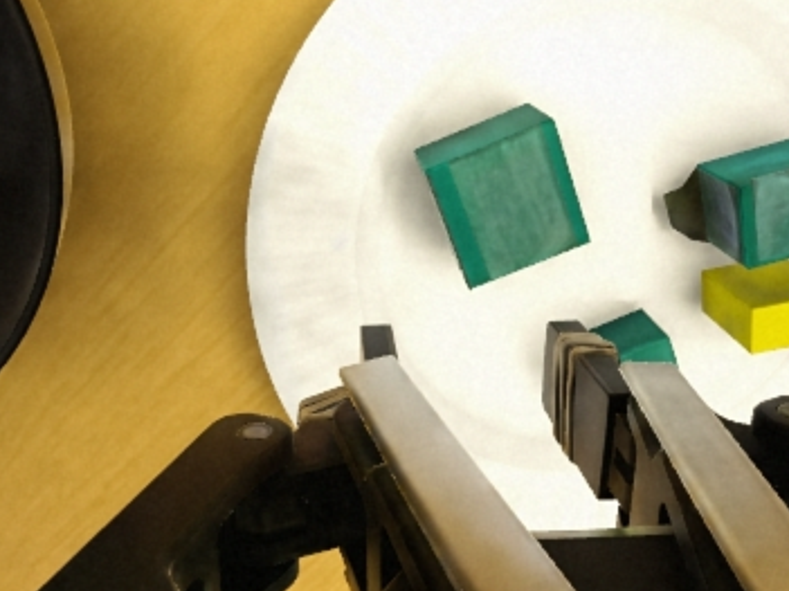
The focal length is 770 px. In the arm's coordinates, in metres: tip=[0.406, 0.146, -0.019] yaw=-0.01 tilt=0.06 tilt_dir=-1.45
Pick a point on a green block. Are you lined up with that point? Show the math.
Green block: at (785, 183)
Going straight down, the gripper lands at: (422, 245)
Offset right in the image ≈ 0.099 m
Offset up in the image ≈ 0.026 m
Image right, in the arm's axes = (cos(yaw), sin(yaw)) = (cos(-0.01), sin(-0.01)) = (1.000, -0.010)
Image up, in the arm's axes = (-sin(yaw), cos(yaw)) = (0.010, 1.000)
Move = offset right · image right + offset up · image up = 0.099 · (1.000, -0.010) + 0.026 · (0.010, 1.000) = (0.099, 0.025) m
Goal = tip + move = (0.406, 0.146) + (0.099, 0.025) = (0.505, 0.171) m
Length of the move = √(0.099² + 0.025²) = 0.102 m
Lined up (within 0.02 m)? 0.102 ≥ 0.02, so no
